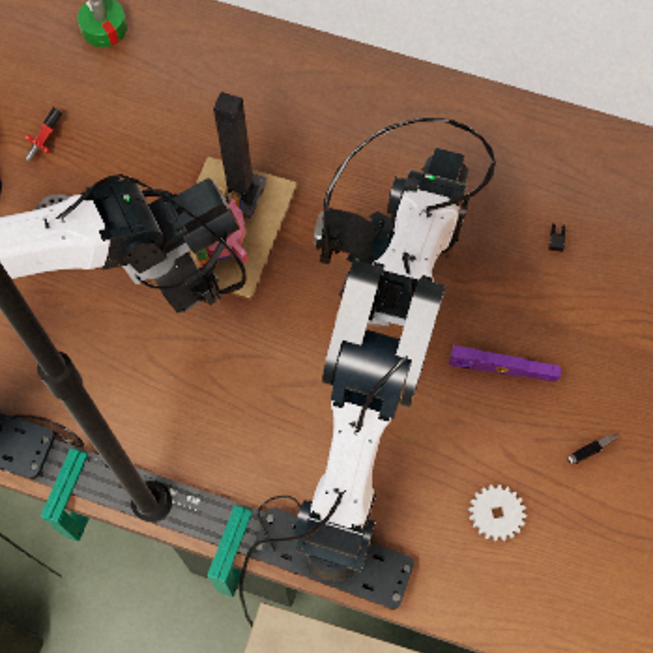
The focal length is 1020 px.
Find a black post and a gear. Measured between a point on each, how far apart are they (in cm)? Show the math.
Black post: pixel (240, 163), depth ≈ 137.2 cm
Gear: pixel (513, 522), depth ≈ 131.8 cm
Offset in the image plane ≈ 59.8 cm
Depth offset = 137.2 - 131.8 = 5.4 cm
Total distance = √(offset in the image plane² + depth offset²) = √(59.8² + 5.4²) = 60.0 cm
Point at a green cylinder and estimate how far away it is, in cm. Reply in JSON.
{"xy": [92, 19], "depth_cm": 156.1}
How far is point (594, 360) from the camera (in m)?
1.40
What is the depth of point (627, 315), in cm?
141.5
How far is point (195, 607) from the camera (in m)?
2.04
